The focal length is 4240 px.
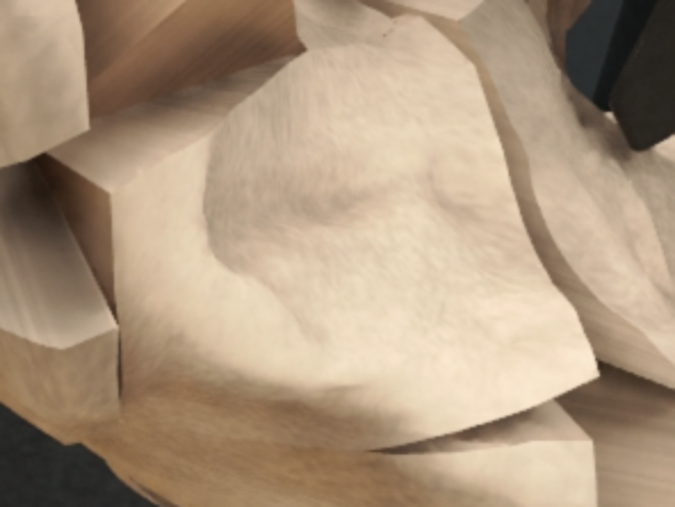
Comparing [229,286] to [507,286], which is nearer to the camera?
[229,286]

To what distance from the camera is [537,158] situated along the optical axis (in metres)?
0.55

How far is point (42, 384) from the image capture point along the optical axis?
488 mm

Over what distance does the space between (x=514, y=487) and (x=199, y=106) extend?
0.06 m

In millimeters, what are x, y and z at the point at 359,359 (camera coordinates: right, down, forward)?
(3, 13, 509)

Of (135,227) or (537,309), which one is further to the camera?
(537,309)

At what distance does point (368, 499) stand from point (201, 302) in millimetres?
45

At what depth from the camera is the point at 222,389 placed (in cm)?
50.2

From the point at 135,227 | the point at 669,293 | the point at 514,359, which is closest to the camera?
the point at 135,227

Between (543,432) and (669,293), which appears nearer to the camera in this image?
(543,432)

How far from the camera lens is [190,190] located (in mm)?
488

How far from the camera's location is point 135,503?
8.240ft

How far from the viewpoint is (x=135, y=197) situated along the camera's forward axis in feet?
1.58

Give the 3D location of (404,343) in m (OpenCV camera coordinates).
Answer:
(0.008, 0.011, 0.514)

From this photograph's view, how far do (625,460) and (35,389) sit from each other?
105 mm

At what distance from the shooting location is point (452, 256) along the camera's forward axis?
1.737 ft

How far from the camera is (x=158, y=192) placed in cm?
48.4

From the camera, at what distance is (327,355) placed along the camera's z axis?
1.658 feet

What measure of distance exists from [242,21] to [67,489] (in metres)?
2.01

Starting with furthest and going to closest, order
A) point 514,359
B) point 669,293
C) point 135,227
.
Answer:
point 669,293 > point 514,359 > point 135,227

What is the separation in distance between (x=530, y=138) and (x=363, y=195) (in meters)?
0.03

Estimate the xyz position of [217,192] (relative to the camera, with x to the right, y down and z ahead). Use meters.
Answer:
(-0.014, -0.007, 0.501)

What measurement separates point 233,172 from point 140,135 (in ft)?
0.04
